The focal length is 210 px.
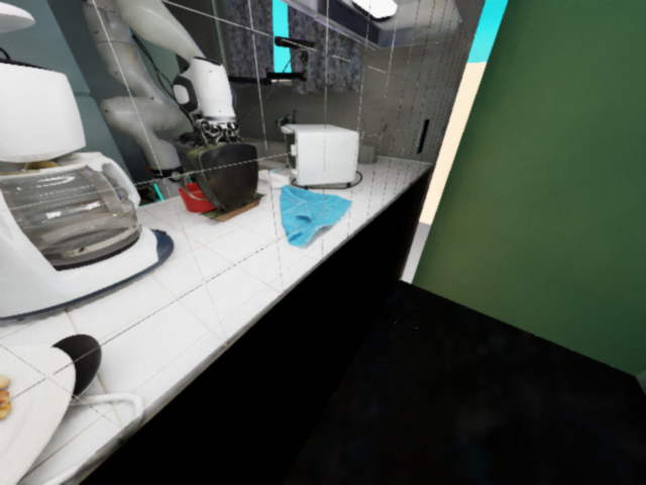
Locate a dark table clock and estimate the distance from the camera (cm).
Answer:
[229,195], 56.7 cm

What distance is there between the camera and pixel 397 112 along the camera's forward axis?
48.55 inches

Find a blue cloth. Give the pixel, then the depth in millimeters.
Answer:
(298, 204), 651 millimeters

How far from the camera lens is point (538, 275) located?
1186mm

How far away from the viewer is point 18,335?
28.8 centimetres

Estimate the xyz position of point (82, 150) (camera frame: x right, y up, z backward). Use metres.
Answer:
(-1.555, 0.596, -1.343)

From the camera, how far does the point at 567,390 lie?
1072 mm

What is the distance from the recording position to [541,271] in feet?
3.84

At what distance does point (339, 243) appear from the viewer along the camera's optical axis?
0.49 metres

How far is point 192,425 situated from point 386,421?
3.251 feet

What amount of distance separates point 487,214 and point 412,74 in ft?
2.89

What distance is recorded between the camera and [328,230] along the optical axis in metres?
0.55

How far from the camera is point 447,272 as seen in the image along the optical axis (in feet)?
4.87

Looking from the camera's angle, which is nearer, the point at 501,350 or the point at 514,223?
the point at 514,223

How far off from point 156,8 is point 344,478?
5.393ft

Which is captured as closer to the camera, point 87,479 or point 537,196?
point 87,479

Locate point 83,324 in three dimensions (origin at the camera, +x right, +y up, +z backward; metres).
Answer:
(-0.350, -0.120, -0.304)

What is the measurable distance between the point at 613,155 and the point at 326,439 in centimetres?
169.5

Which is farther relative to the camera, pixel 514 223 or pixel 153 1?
pixel 514 223
